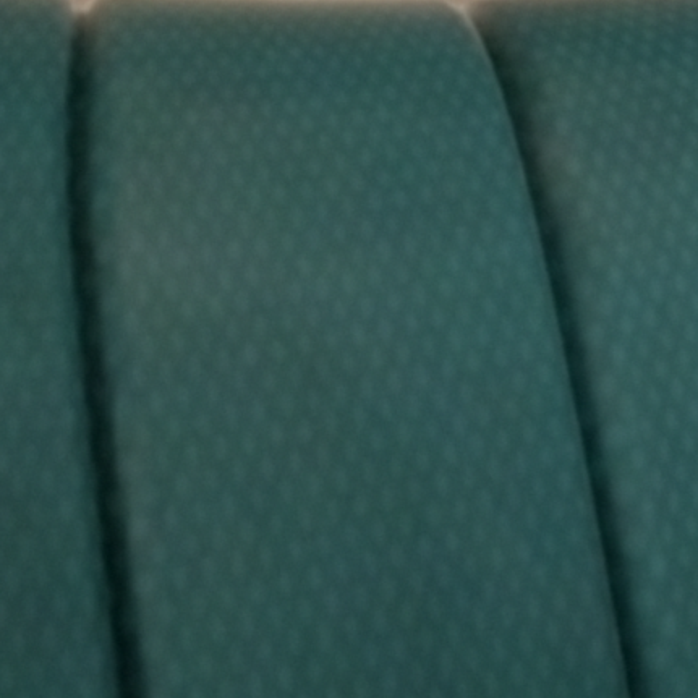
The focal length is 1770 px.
- range to point (658, 183): 3.6in.
- range to point (404, 75): 3.6in.
- range to point (293, 295): 3.3in.
- range to point (551, 394): 3.4in.
